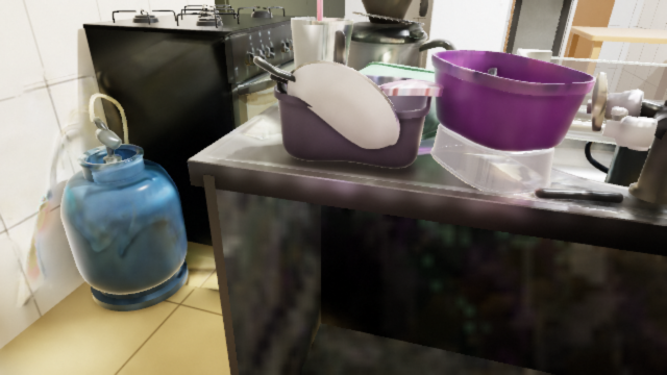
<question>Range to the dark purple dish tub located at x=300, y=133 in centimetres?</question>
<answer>49.8 cm.</answer>
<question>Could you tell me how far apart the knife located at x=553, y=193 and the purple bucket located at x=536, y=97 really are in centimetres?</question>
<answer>10.9 cm.</answer>
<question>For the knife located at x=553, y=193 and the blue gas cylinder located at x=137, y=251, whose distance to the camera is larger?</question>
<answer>The blue gas cylinder.</answer>
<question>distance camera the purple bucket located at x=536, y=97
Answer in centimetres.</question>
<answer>38.9 cm.</answer>
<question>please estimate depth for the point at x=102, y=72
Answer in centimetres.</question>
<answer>140.3 cm.</answer>
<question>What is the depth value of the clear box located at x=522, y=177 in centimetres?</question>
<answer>44.6 cm.</answer>
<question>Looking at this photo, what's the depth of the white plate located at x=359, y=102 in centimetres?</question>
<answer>43.4 cm.</answer>
